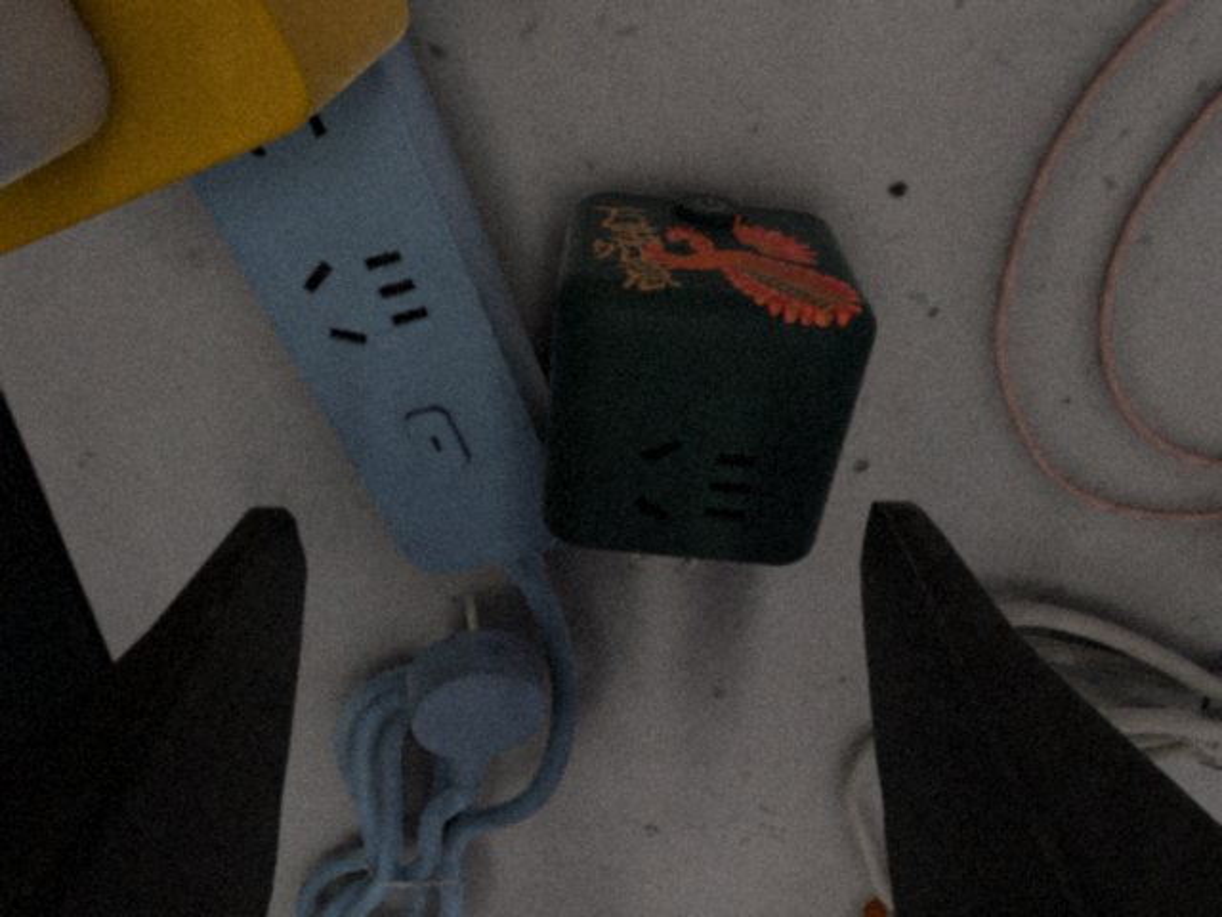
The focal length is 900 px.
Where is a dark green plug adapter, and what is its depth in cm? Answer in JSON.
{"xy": [713, 377], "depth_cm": 15.8}
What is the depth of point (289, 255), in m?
0.18
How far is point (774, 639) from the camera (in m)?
0.28
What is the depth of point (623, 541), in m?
0.18
